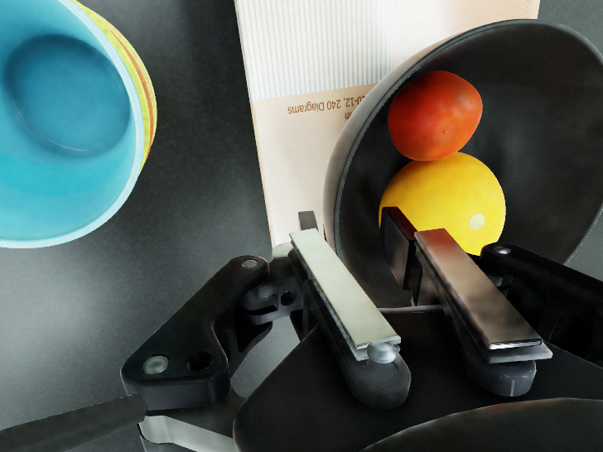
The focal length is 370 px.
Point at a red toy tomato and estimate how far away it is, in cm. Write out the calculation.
Position in the image: (453, 117)
Edge pixels: (404, 87), (463, 146)
Apparent size = √((463 − 404)² + (146 − 87)²) = 83 px
Physical size ≈ 4.6 cm
Depth = focal length × physical size / apparent size = 370 × 4.6 / 83 = 20.5 cm
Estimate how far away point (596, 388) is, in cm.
7.5
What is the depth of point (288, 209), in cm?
24.6
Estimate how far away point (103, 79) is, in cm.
17.5
